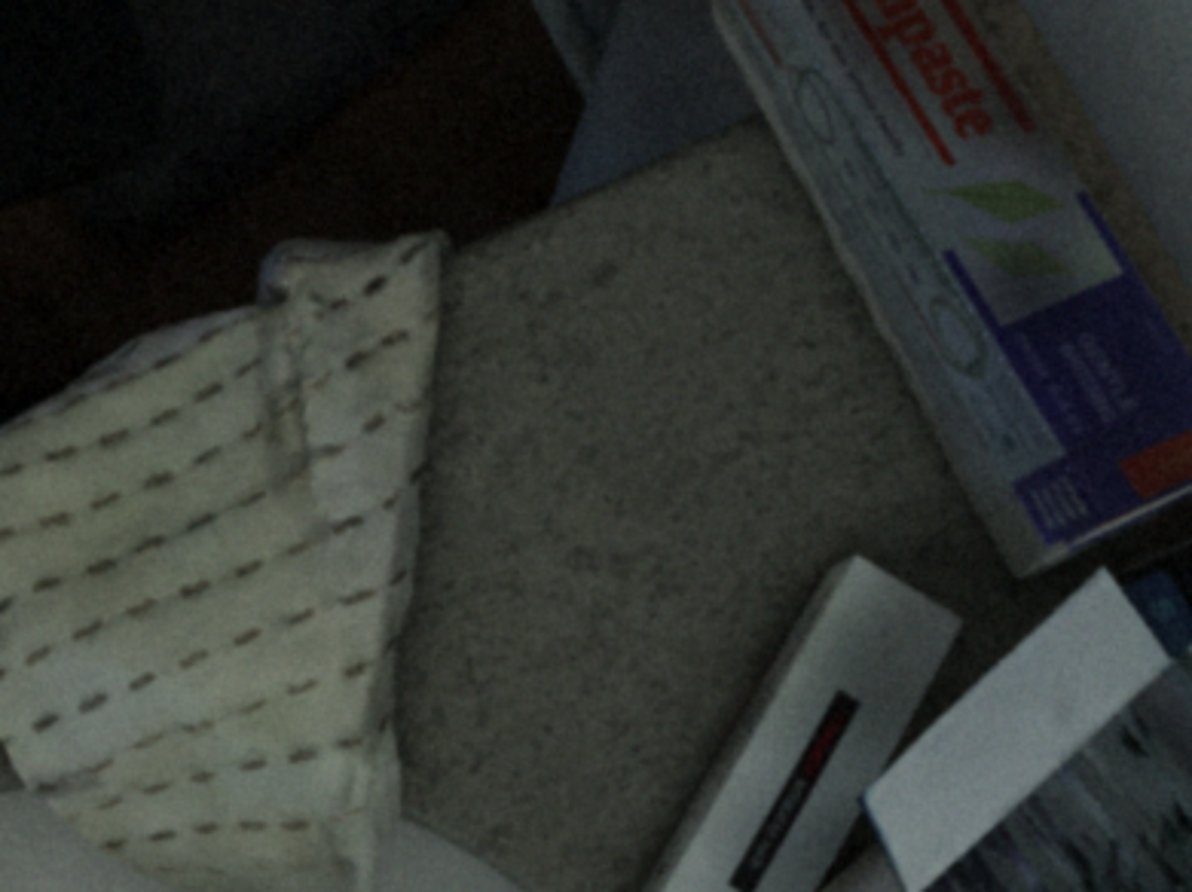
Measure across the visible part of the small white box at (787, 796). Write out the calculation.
Real size ~ 5.1 cm
Endpoints: (713, 754), (849, 831)
Size in the image = sqrt((849 - 713)**2 + (831 - 754)**2) = 156 px
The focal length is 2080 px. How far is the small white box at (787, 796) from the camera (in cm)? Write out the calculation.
Depth = focal length * real size / size in the image = 2080 * 5.1 / 156 = 68.0 cm
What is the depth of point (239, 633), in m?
0.673
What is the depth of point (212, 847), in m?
0.711
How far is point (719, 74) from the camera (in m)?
0.965
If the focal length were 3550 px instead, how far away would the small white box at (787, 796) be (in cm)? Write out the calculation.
Depth = focal length * real size / size in the image = 3550 * 5.1 / 156 = 116.1 cm
